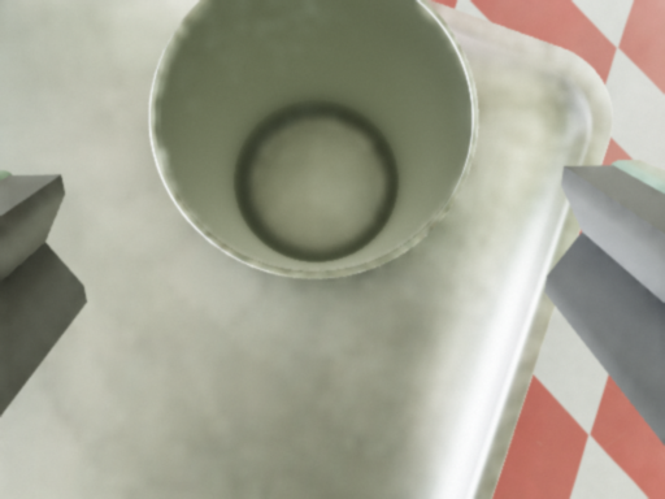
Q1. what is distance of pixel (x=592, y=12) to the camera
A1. 30.9 cm.

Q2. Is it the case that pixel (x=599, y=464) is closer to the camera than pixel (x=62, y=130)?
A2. No.

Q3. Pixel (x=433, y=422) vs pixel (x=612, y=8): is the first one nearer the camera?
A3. Yes.

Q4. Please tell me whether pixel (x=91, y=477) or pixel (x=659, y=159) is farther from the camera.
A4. Pixel (x=659, y=159).

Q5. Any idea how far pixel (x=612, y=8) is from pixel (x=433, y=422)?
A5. 25.3 cm.

